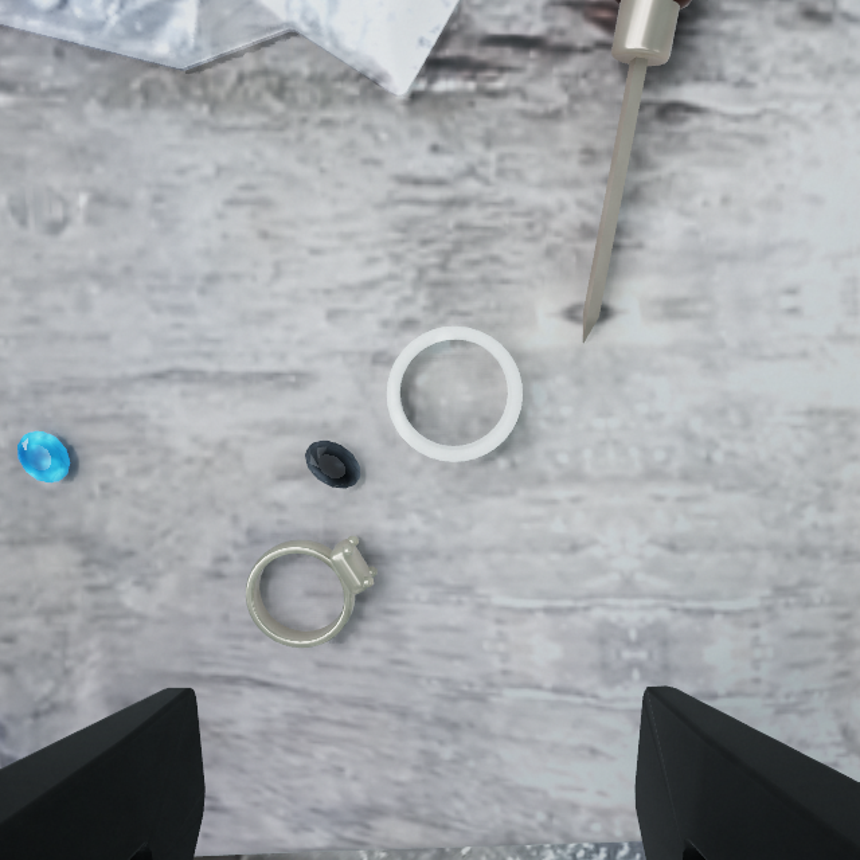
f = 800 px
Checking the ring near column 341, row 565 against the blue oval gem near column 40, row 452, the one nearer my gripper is the ring.
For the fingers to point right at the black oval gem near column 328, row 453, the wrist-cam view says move up.
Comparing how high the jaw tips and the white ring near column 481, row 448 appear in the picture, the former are lower.
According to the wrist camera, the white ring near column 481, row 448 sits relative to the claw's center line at 1.5 centimetres up.
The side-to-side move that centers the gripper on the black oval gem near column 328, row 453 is 1.5 centimetres to the left.
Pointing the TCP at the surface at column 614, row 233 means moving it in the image up.
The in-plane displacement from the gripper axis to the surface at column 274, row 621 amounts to 2.5 centimetres to the left and 1.5 centimetres down.
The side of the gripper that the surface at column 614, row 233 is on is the right.
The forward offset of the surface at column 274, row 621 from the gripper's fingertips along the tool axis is 4.9 centimetres.
